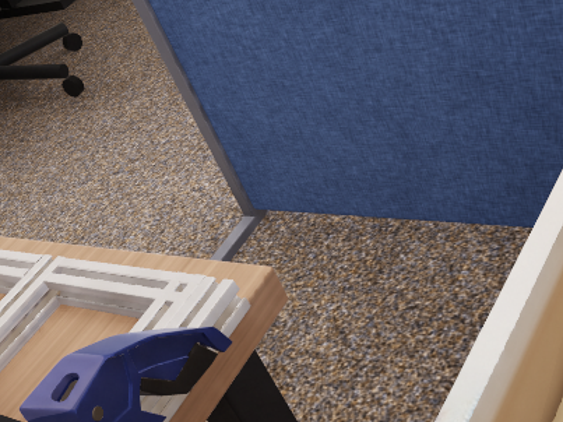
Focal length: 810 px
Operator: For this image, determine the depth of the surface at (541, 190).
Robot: 106.7 centimetres
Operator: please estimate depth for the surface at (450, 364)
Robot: 102.4 centimetres
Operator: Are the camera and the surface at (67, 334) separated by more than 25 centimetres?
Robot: yes
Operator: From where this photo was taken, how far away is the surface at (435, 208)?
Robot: 119.2 centimetres
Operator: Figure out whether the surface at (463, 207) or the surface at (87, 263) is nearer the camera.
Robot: the surface at (87, 263)
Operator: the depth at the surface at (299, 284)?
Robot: 126.9 centimetres
